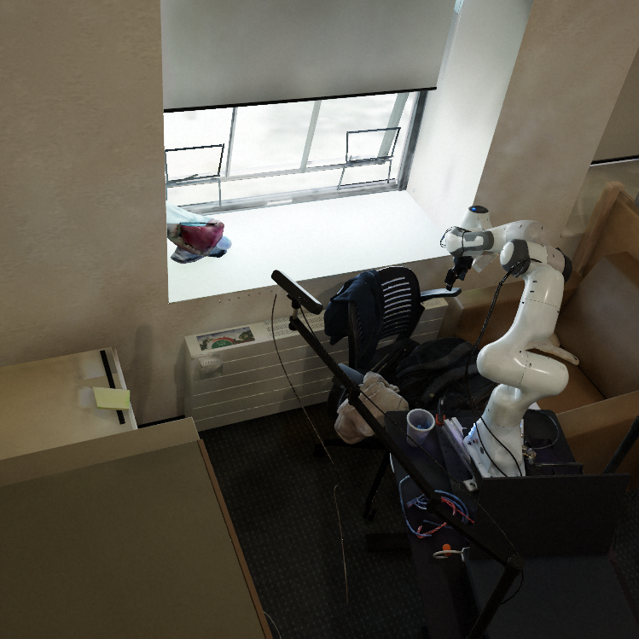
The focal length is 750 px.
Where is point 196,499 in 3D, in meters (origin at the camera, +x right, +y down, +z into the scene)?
(-0.338, 0.495, 2.079)

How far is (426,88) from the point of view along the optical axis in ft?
9.80

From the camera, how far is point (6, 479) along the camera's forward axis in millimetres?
2058

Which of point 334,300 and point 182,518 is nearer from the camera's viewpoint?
point 182,518

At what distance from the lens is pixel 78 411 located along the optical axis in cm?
241.2

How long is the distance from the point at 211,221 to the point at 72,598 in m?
1.54

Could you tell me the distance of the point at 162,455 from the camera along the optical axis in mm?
2174

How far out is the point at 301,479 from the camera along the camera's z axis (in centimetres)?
310.4

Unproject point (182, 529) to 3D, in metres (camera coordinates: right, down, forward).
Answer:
(-0.362, 0.557, 2.008)

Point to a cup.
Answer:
(420, 415)

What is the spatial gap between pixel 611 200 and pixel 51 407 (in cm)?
238.2

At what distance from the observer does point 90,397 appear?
8.070 feet

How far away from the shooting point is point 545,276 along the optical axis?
210.5cm

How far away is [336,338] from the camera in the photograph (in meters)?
2.86

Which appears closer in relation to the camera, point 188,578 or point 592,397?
point 188,578

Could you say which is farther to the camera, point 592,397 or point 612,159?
point 612,159

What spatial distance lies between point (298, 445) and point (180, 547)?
1283 mm

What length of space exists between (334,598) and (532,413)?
984 mm
